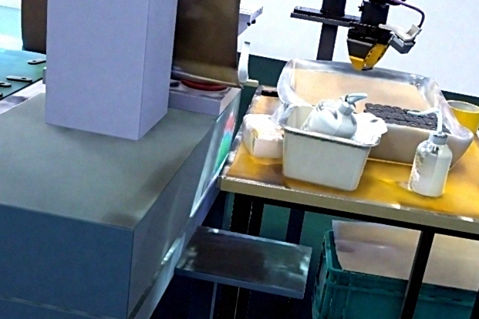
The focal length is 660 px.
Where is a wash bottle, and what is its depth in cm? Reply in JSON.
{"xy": [424, 166], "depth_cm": 111.8}
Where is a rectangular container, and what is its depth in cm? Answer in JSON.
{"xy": [311, 151], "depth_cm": 107.4}
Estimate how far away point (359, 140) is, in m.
1.076
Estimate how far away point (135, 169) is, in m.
0.848
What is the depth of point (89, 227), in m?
0.708
